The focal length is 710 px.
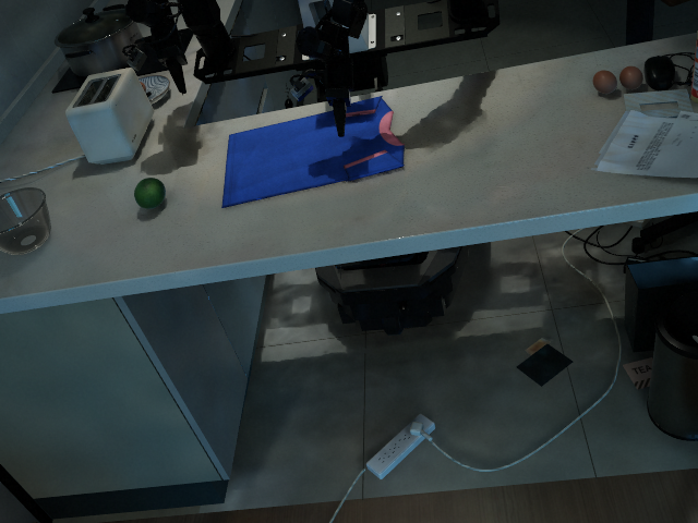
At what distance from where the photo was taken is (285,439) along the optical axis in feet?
6.828

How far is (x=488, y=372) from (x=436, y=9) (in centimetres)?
103.3

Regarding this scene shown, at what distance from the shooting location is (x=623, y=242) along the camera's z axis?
2.390m

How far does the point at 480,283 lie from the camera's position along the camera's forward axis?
2.391 meters

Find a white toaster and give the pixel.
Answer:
(108, 120)

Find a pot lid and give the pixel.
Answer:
(100, 21)

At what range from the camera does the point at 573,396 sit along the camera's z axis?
1978 mm

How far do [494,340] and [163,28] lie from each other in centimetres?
130.1

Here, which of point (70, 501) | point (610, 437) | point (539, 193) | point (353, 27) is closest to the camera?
point (539, 193)

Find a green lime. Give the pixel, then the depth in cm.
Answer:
(153, 197), 154.7 cm

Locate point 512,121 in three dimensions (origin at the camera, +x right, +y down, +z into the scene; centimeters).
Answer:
(35.3, -30.4, 153.9)

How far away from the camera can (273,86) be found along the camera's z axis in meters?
3.006

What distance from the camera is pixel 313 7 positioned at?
1.732 m

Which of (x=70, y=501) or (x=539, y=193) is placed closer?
(x=539, y=193)

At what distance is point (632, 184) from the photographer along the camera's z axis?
1292 millimetres

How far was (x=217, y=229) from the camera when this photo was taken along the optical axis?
1.474 meters

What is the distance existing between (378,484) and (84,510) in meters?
0.843

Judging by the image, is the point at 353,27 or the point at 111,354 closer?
the point at 353,27

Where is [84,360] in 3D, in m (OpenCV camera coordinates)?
(-0.589, 0.220, 1.583)

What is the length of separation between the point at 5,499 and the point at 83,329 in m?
0.715
